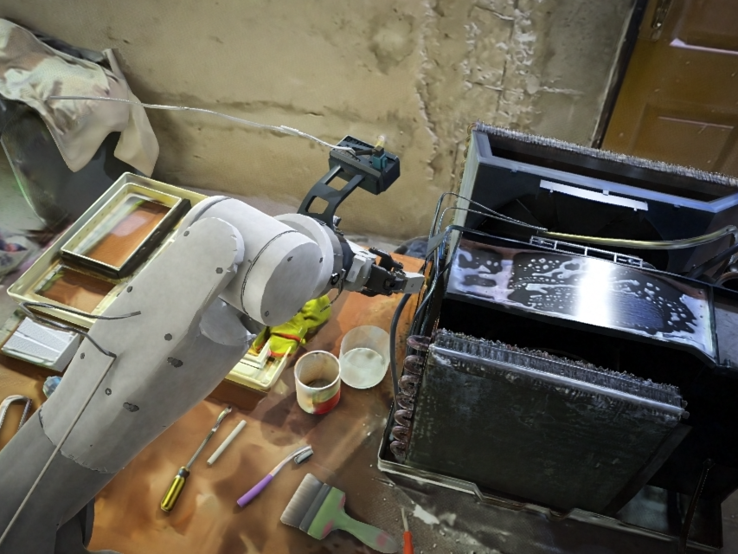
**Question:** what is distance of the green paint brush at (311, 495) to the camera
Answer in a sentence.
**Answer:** The distance between the lens and the green paint brush at (311, 495) is 101.4 cm.

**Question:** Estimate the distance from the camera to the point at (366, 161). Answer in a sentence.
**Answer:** From the lens, the point at (366, 161) is about 64.2 cm away.

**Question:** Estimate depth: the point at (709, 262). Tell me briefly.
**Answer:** The depth at the point at (709, 262) is 97.0 cm.

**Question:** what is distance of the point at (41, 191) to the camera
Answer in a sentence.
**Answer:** From the lens, the point at (41, 191) is about 223.8 cm away.

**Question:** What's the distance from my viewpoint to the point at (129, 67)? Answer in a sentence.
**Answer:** The z-distance from the camera to the point at (129, 67) is 215.6 cm.

